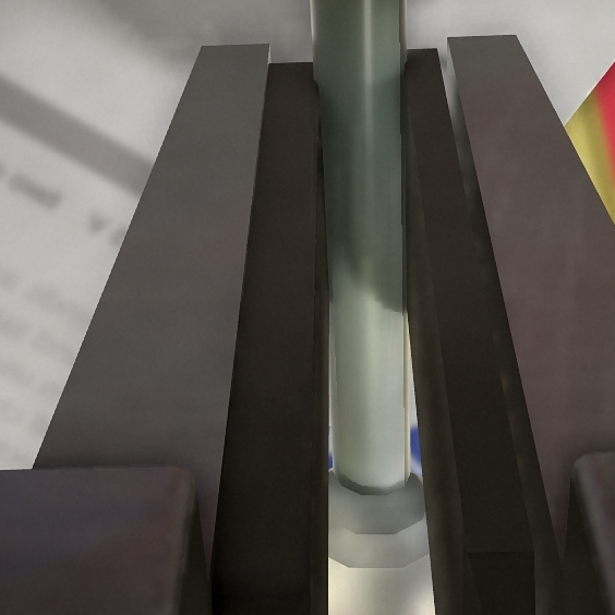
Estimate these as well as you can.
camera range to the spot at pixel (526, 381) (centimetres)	4.5
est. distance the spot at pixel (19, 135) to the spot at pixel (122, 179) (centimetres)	0.9
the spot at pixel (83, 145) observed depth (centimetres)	10.0
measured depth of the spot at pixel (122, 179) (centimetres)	10.2
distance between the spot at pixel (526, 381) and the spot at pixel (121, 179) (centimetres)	6.2
